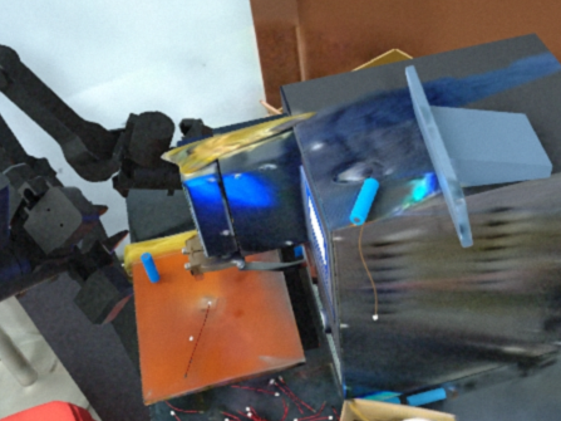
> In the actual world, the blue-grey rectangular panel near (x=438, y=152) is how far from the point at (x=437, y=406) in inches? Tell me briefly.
Just about 17.2 inches.
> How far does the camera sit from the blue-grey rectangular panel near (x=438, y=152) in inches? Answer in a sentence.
The blue-grey rectangular panel near (x=438, y=152) sits about 22.5 inches away.
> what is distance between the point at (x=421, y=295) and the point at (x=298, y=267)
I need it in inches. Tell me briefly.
Just about 7.0 inches.
